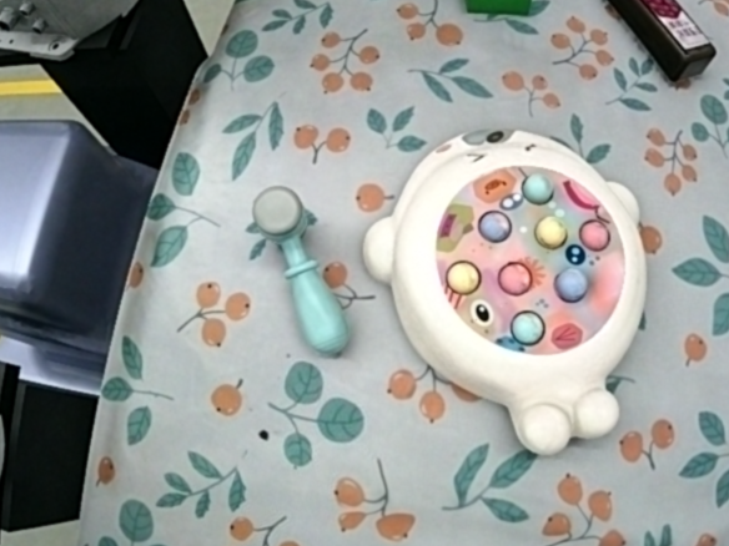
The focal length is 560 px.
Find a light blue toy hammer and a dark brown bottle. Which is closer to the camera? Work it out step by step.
Light blue toy hammer: pixel (313, 308), depth ≈ 39.9 cm
Dark brown bottle: pixel (670, 55), depth ≈ 48.1 cm
Comparison: 39.9 < 48.1
Closer to the camera: light blue toy hammer
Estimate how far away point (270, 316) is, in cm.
43.3
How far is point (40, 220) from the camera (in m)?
0.47
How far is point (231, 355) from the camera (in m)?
0.42
